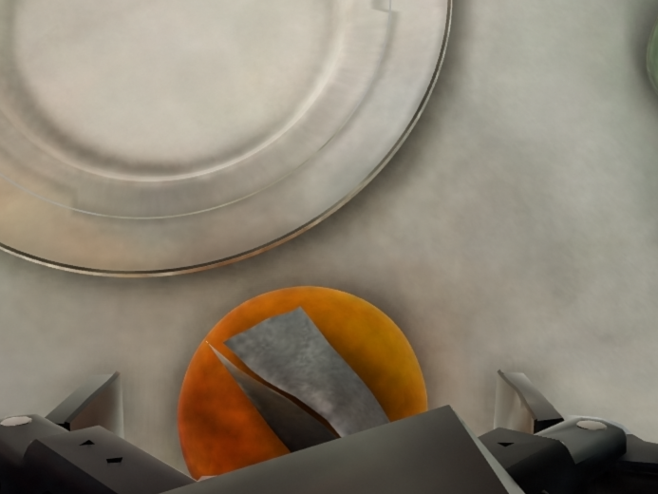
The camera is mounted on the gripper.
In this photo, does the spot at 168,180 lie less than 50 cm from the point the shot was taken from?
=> Yes
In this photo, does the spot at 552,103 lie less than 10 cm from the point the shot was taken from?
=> No
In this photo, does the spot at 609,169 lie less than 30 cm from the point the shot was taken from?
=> Yes
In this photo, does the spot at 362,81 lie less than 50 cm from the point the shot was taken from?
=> Yes
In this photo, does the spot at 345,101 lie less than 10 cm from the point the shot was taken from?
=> No
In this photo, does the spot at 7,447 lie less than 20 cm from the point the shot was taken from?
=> Yes
